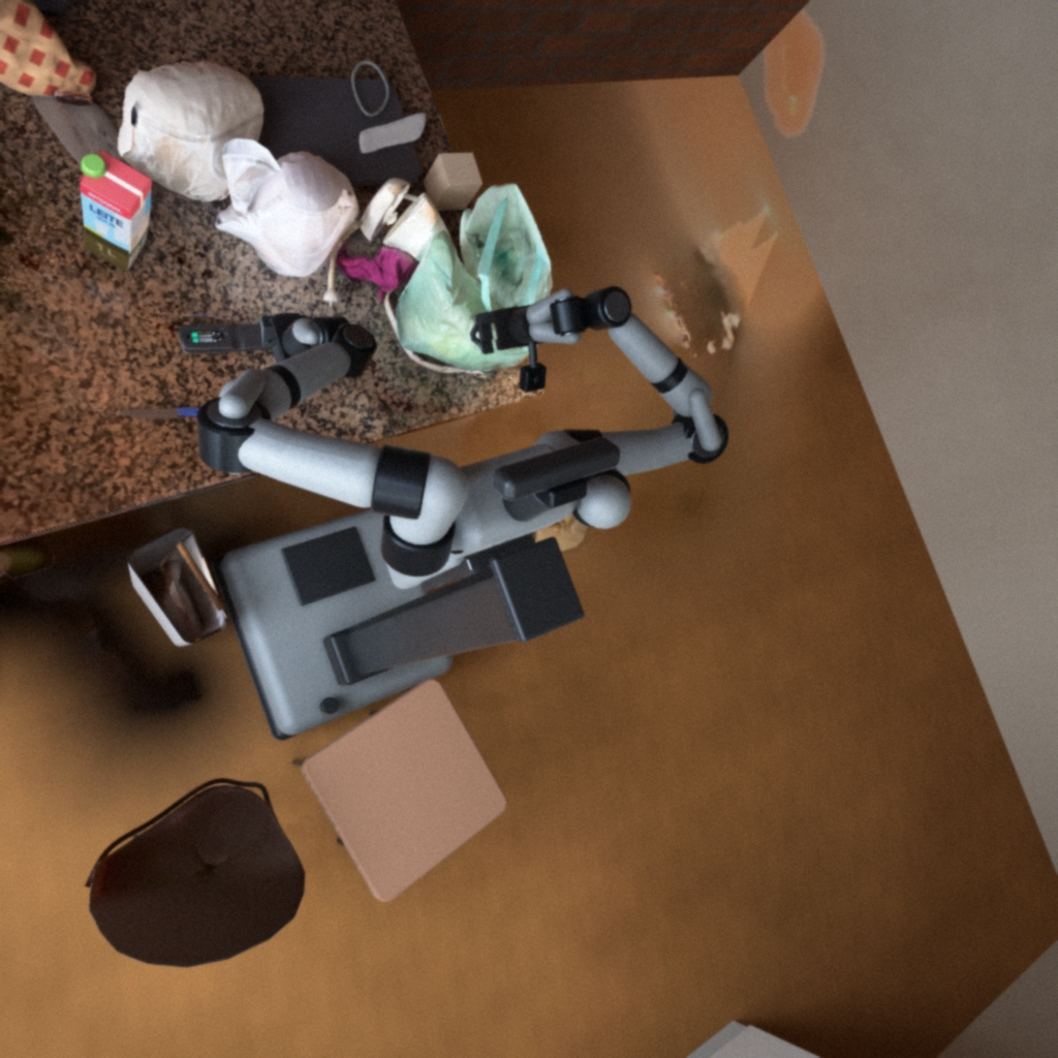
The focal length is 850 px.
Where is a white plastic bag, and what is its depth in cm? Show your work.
Location: (314, 207)
Endpoints: (248, 242), (311, 154)
Size in the image = √((311 − 248)² + (242 − 154)²) = 108 px
Real size ≈ 19.6 cm
Depth = focal length × real size / size in the image = 850 × 19.6 / 108 = 154.3 cm
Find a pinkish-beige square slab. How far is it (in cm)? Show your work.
Location: (396, 805)
Endpoints: (337, 833), (476, 745)
Size in the image = √((476 − 337)² + (833 − 745)²) = 165 px
Real size ≈ 35.0 cm
Depth = focal length × real size / size in the image = 850 × 35.0 / 165 = 180.3 cm
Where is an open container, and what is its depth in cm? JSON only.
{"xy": [174, 556], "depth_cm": 213.6}
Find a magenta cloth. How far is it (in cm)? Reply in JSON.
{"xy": [378, 268], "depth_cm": 167.9}
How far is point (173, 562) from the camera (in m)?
2.17
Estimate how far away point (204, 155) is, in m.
1.47
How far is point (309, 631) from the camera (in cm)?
208.4
